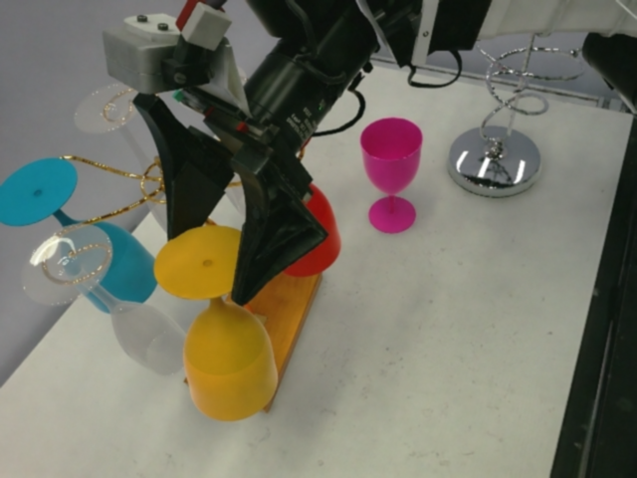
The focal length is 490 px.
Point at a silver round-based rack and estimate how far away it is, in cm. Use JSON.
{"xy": [489, 156], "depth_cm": 79.5}
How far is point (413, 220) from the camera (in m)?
0.775
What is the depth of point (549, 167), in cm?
80.5
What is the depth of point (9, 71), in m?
0.580
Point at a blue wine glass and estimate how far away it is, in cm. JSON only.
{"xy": [49, 185], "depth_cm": 43.1}
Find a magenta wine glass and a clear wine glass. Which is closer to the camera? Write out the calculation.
Magenta wine glass: pixel (387, 166), depth ~ 64.4 cm
Clear wine glass: pixel (79, 259), depth ~ 37.7 cm
Compare the depths: 37.7 < 64.4
Closer: clear wine glass
